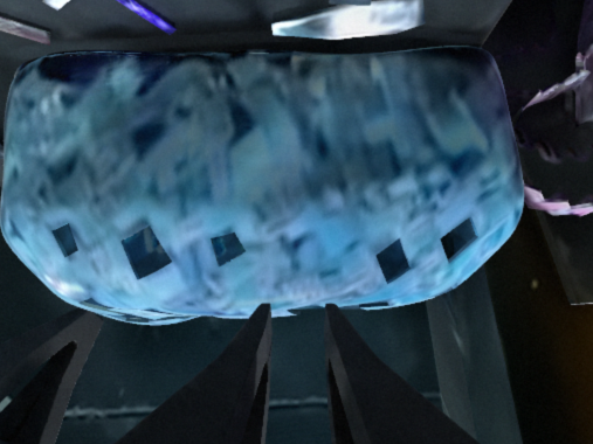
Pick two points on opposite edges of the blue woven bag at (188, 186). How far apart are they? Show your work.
True span ≈ 21.0 cm
Edge pixels: (2, 189), (523, 182)
Span in the image = √((523 − 2)² + (189 − 182)²) = 521 px
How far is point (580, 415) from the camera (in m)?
0.247
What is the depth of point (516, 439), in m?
0.202
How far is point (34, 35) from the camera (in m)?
0.152
